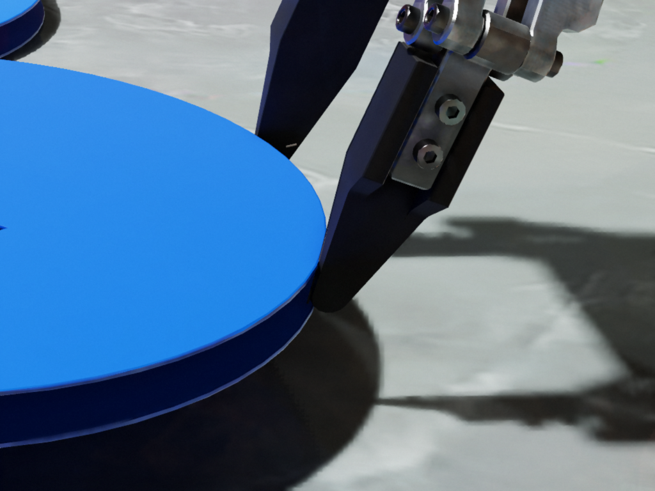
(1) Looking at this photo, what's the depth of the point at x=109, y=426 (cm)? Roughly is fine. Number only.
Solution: 32
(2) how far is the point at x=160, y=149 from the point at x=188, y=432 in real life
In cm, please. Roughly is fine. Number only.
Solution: 8
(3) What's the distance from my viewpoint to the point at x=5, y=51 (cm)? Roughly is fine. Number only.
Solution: 57
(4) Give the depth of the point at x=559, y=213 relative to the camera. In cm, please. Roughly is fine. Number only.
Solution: 49
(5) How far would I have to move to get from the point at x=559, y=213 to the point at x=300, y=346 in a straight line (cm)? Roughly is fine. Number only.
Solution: 12
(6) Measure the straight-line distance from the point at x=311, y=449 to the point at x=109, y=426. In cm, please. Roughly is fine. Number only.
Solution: 6
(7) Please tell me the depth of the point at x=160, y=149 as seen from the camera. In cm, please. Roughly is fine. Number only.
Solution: 41
